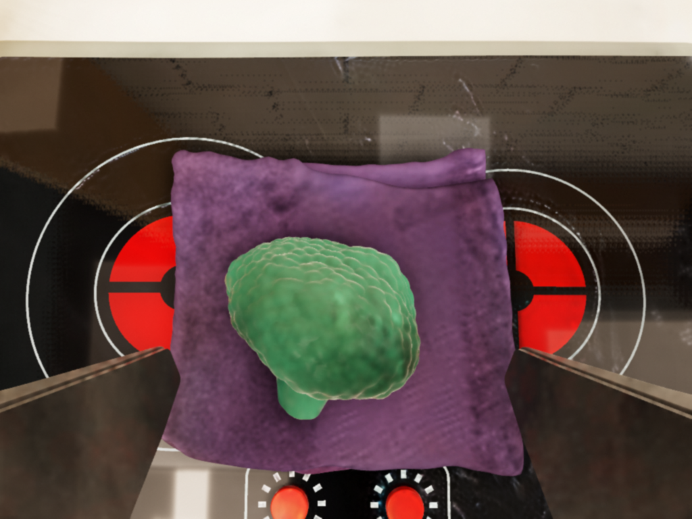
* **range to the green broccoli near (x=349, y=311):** 9 cm
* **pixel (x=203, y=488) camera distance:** 15 cm
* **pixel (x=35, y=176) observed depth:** 16 cm
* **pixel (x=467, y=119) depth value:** 16 cm
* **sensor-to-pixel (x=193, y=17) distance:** 17 cm
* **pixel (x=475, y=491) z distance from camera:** 15 cm
